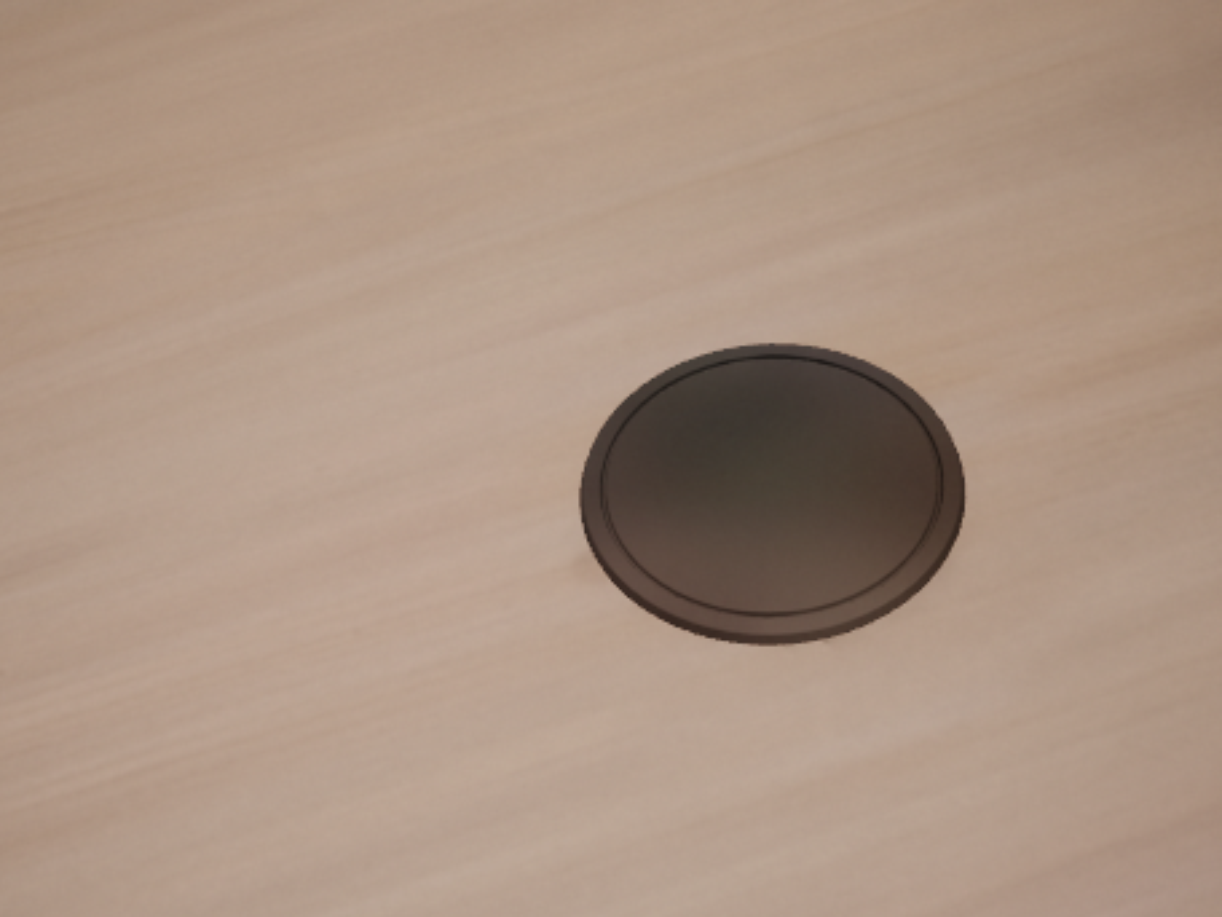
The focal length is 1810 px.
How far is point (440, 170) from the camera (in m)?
0.284
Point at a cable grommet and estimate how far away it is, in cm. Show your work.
Position in the image: (719, 473)
Opposite edges: (578, 494), (964, 494)
Apparent size = 964 − 578 = 386 px
Actual size ≈ 4.9 cm
Distance from the camera = focal length × actual size / apparent size = 1810 × 4.9 / 386 = 23.0 cm
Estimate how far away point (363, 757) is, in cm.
21.8
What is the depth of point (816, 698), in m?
0.216
